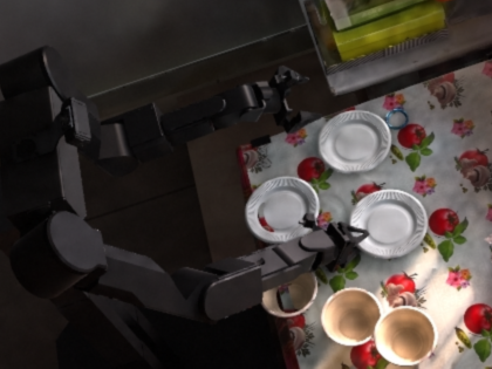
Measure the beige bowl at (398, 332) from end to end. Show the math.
Physical span ≈ 13.6 cm
Endpoints: (383, 358), (427, 313)
Apparent span = √((427 − 383)² + (358 − 313)²) = 63 px
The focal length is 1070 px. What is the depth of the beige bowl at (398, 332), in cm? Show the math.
Depth = focal length × physical span / apparent span = 1070 × 13.6 / 63 = 231.0 cm
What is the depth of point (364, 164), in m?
2.580
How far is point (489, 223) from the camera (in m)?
2.437
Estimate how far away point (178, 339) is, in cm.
294.9
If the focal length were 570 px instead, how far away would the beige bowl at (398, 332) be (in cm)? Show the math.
Depth = focal length × physical span / apparent span = 570 × 13.6 / 63 = 123.0 cm
